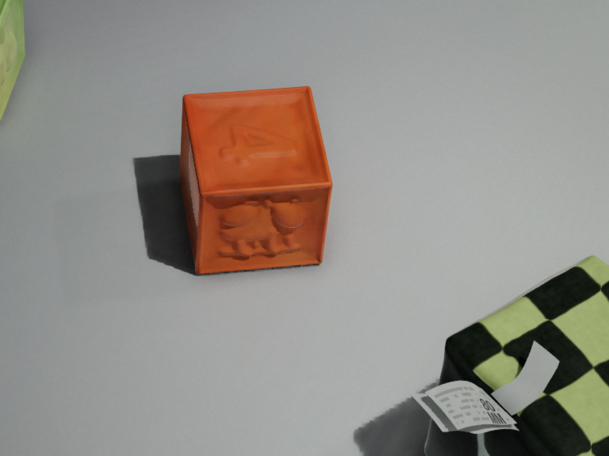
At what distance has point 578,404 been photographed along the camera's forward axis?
0.73 m

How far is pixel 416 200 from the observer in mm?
894

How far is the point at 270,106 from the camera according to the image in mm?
853

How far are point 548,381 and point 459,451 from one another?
59 millimetres

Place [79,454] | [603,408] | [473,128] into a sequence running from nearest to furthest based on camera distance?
[603,408] < [79,454] < [473,128]

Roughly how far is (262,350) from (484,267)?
10.5cm

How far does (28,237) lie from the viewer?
866 millimetres

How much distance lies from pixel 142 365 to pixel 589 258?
7.28 inches

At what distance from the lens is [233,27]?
94.9cm

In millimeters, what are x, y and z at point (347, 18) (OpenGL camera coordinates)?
(20, 97, -958)

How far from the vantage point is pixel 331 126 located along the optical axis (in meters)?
0.92

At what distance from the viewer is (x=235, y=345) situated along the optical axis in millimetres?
840

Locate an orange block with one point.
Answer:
[264,184]

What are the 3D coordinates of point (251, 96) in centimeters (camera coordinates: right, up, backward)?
(-2.2, 5.4, -85.3)

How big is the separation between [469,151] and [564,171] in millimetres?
43

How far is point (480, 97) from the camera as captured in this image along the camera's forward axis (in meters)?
0.93

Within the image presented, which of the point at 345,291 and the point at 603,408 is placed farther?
the point at 345,291

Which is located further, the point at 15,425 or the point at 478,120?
the point at 478,120
